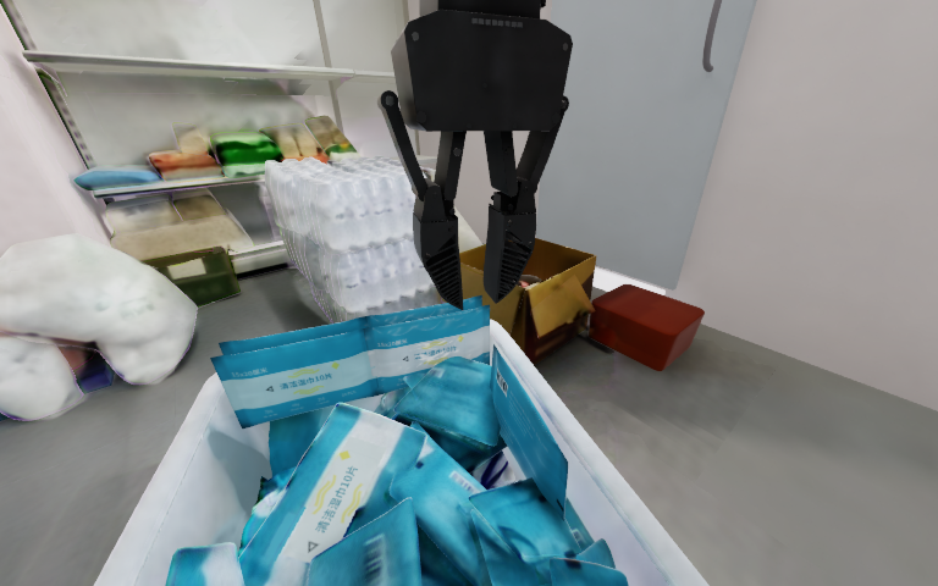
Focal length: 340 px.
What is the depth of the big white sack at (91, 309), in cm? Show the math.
True size ≈ 32.0 cm
Opposite edges: (77, 346), (116, 249)
Size in pixels = √((116 - 77)² + (346 - 249)²) = 105 px
Distance = focal length × true size / size in pixels = 340 × 32.0 / 105 = 103.6 cm
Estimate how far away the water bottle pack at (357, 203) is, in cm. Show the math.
True size ≈ 23.9 cm
Opposite edges: (354, 173), (362, 247)
Size in pixels = √((362 - 354)² + (247 - 173)²) = 74 px
Distance = focal length × true size / size in pixels = 340 × 23.9 / 74 = 109.8 cm
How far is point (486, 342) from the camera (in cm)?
39.2
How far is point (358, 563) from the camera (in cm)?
19.9
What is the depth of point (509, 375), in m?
0.290
